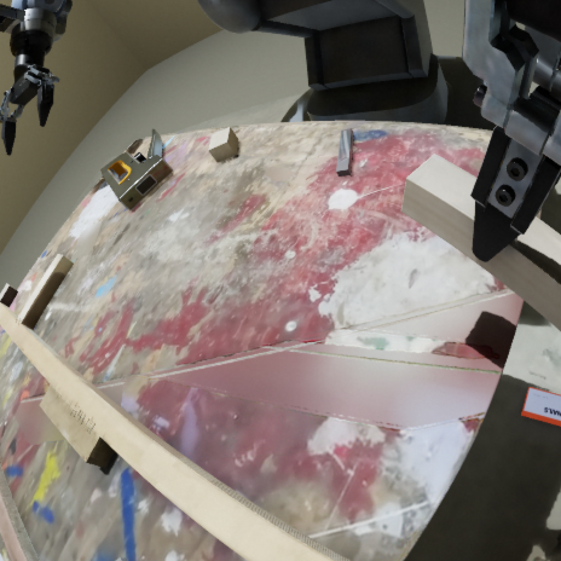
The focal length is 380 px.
Of the metallic staple gun at [137, 168] and the rectangular block at [432, 192], which lies nearer to the camera? Reply in plain English.
Answer:
Between the rectangular block at [432, 192] and the metallic staple gun at [137, 168], the nearer to the camera turns out to be the rectangular block.
Could you estimate how far the small pale block at [229, 146] is from the camera? In centimetres, please. No need to be exact. Reply in plain English.
Answer:
The small pale block at [229, 146] lies at roughly 40 cm from the camera.
dist the metallic staple gun at [137, 168] to the grey rectangular bar at [342, 165]? In centimetres, please. No need to be exact. Reply in plain English.
Answer:
Measured point to point, the metallic staple gun at [137, 168] and the grey rectangular bar at [342, 165] are 29 cm apart.
Estimate depth: the grey rectangular bar at [342, 165]. In centimetres, please. No need to be exact. Reply in plain English.
Answer:
As far as I can tell, the grey rectangular bar at [342, 165] is 31 cm from the camera.
Determine whether the spot at pixel [551, 52] is positioned farther from the camera than the spot at pixel [249, 504].
Answer:
no
What's the camera depth reading for the spot at pixel [539, 236]? In centimetres, please. No need to be exact. Reply in plain English.
Answer:
Seen from the camera, the spot at pixel [539, 236] lies at a depth of 12 cm.
